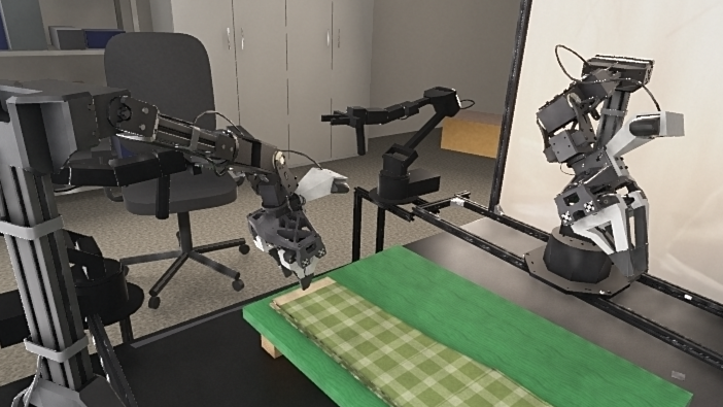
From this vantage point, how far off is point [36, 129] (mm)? 355 millimeters, roughly.
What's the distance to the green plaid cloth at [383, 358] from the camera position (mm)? Roughly 674 millimeters.
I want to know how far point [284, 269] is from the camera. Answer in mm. Looks like 811 millimeters.
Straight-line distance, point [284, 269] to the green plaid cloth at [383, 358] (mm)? Close to 234 millimeters.
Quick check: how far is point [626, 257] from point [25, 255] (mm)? It comes to 598 millimeters.
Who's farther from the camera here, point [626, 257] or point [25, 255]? point [626, 257]
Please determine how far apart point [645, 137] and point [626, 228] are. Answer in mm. About 109 millimeters apart.
